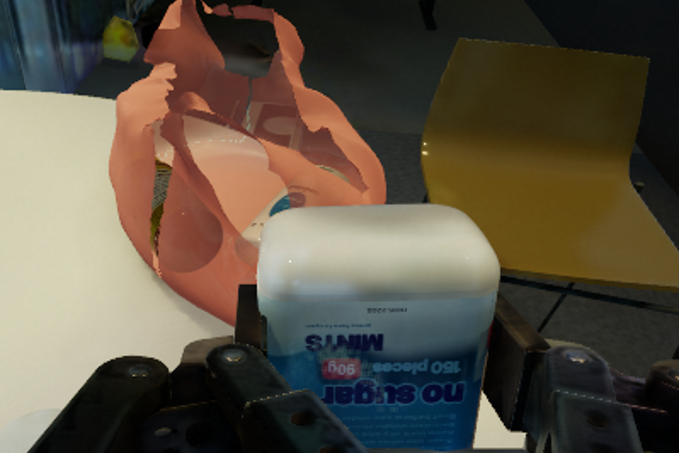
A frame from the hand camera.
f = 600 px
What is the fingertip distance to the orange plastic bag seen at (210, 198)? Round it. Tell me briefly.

15 centimetres away.

